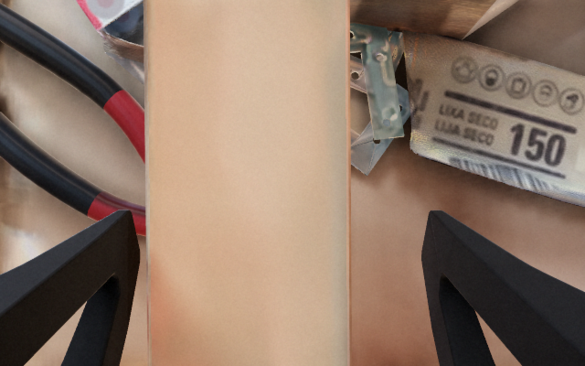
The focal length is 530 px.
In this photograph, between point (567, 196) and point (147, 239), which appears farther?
point (567, 196)

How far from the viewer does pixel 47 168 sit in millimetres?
210

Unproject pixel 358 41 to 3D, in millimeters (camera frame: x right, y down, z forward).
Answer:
(28, -60, 225)

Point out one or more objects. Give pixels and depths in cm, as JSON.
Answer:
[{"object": "printed beige paper strip", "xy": [460, 83], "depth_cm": 22.6}]

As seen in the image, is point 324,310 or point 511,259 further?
point 324,310

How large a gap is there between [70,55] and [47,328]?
0.161 metres

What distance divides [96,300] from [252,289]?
32 mm

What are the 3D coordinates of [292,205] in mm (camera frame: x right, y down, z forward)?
(0, 5, 110)

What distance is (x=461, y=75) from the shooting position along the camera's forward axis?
22.6 cm

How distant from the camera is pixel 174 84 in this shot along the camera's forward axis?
0.112 meters

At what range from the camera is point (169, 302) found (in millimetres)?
110

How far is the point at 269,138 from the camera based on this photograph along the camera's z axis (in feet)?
0.364

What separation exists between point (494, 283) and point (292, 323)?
4.4 cm

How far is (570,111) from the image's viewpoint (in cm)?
22.7

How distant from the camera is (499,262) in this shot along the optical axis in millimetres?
85

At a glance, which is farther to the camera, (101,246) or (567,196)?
(567,196)

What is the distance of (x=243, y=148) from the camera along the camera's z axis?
0.364 feet

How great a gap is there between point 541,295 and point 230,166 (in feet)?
0.209
